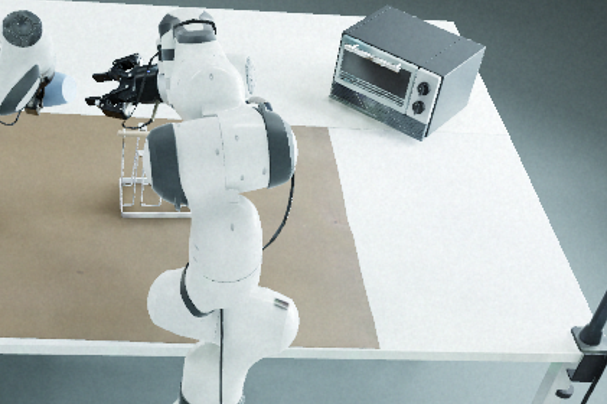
Q1. What's the actual width of the oven (m)? Leave out the unit.
A1. 0.37

Q2. What's the z-distance of the oven from the camera (m)? Leave out the unit.
A2. 2.38

Q3. Along the viewing direction, how far away is the white wire cup holder located at (x=144, y=133) (m)? Leave out the unit.
A3. 2.10

